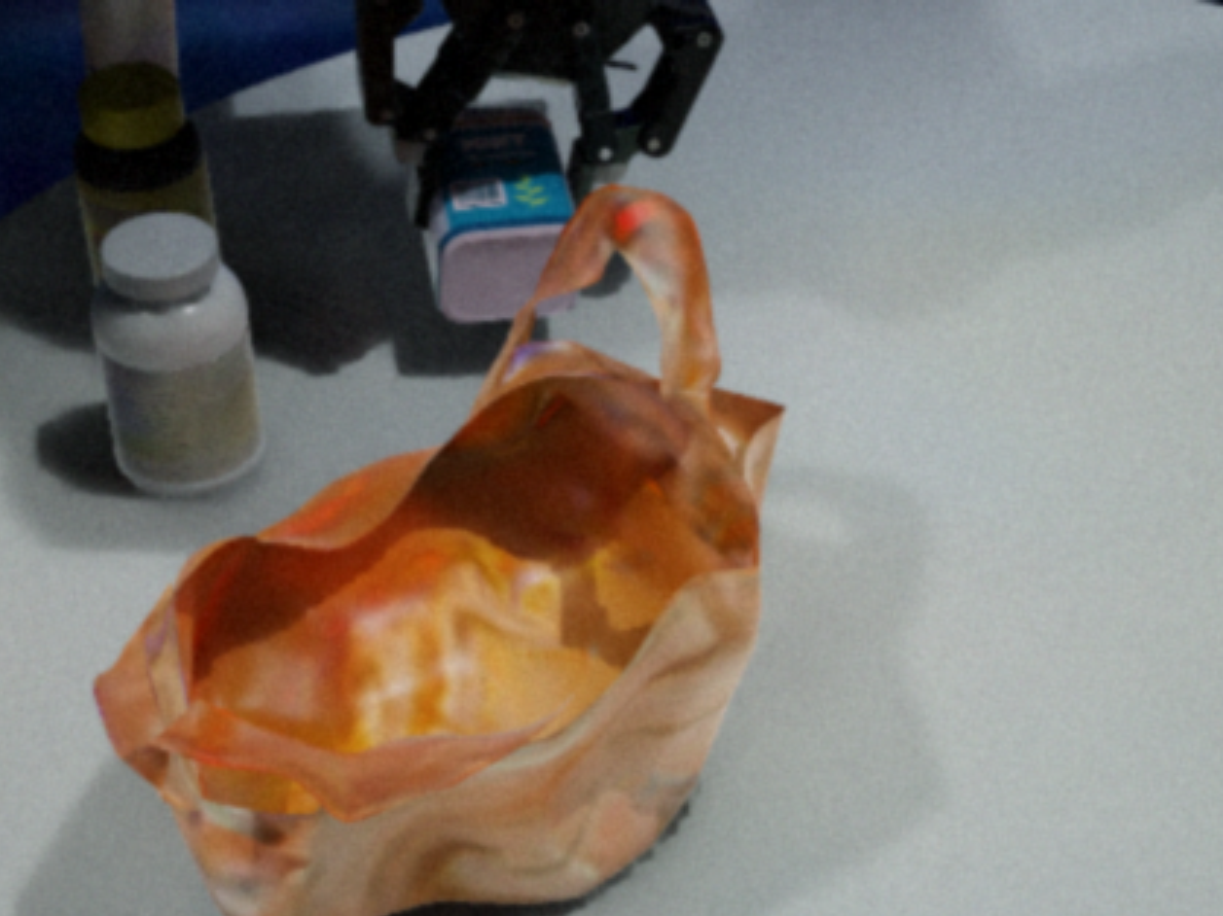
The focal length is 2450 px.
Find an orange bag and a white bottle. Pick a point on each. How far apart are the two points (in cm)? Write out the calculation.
Orange bag: at (401, 692), depth ~ 83.2 cm
White bottle: at (199, 433), depth ~ 89.8 cm
Offset across the image ~ 12.2 cm
Depth offset = 89.8 - 83.2 = 6.6 cm
Distance = sqrt(offset across the image**2 + depth offset**2) = sqrt(12.2**2 + 6.6**2) = 13.9 cm
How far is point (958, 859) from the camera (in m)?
0.786
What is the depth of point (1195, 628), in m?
0.868
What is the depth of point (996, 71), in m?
1.157
